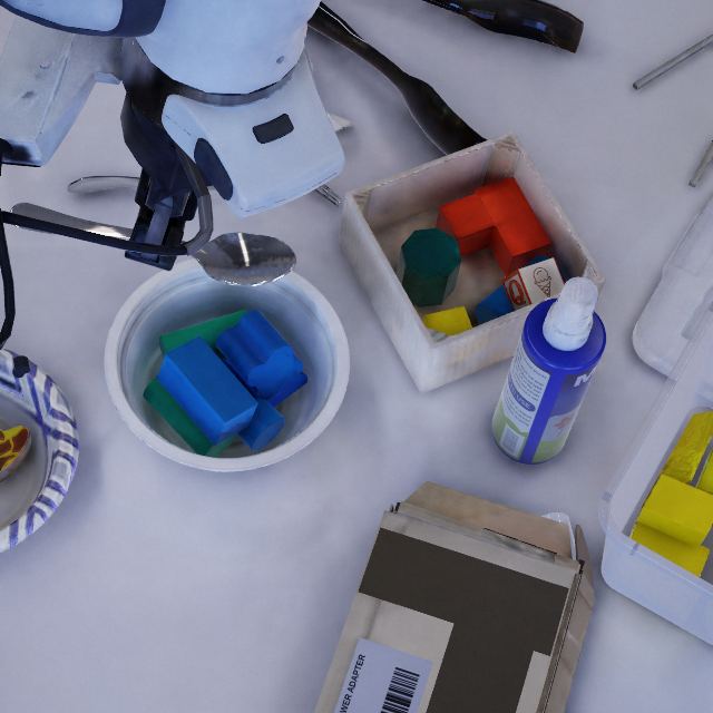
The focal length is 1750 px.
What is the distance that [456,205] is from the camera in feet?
3.983

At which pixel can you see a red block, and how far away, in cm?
[511,205], 121.7 cm

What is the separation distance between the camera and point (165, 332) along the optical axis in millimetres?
1163

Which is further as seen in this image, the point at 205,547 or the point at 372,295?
the point at 372,295

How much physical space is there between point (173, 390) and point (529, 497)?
244mm

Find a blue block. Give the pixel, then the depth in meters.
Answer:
(199, 379), 1.095 meters

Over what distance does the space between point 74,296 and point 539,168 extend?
1.146 feet

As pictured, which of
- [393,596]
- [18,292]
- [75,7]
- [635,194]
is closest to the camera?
[75,7]

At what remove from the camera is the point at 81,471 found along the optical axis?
1.133 meters

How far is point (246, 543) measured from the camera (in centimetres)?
111.9

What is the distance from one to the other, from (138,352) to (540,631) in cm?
31.6

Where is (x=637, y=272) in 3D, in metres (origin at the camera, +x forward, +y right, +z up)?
(1.239, 0.199, 0.060)

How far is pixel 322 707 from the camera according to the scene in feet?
3.372

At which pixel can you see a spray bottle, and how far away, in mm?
(538, 401), 1079 mm

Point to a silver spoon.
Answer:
[235, 253]

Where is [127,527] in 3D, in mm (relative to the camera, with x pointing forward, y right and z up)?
(1117, -146, -109)

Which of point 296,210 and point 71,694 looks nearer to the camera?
point 71,694

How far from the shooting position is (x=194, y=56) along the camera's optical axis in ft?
2.723

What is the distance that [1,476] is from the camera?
1.112 m

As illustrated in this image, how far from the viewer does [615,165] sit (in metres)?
1.281

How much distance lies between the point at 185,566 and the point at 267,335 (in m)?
0.155
